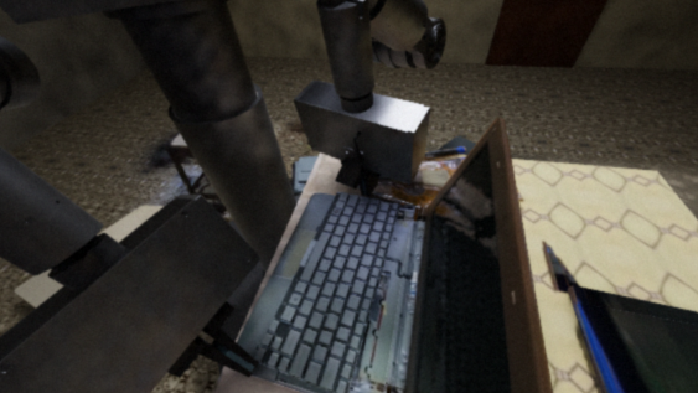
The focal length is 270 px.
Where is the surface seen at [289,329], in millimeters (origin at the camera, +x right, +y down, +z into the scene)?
(-66, 150, 310)

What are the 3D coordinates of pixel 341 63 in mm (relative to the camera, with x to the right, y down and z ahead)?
(-6, -119, 243)

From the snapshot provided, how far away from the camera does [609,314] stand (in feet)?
0.953

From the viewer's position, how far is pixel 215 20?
367mm

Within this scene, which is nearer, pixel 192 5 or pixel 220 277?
pixel 220 277

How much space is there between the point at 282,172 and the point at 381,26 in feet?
1.231

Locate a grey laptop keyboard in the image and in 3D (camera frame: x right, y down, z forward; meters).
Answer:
[327, 316], at (-0.023, 0.138, 0.313)

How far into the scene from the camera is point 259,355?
0.292 meters

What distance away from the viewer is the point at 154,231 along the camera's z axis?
0.202m

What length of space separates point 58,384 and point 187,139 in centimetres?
37.6

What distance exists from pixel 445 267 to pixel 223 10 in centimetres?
43.9

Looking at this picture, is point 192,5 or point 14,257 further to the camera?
point 192,5

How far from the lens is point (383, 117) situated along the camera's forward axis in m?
0.280

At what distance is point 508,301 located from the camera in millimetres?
168

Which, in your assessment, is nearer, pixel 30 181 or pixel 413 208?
pixel 30 181

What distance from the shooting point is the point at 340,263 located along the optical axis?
0.358m

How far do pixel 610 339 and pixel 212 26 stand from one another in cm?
59.5

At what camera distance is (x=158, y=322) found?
7.93 inches
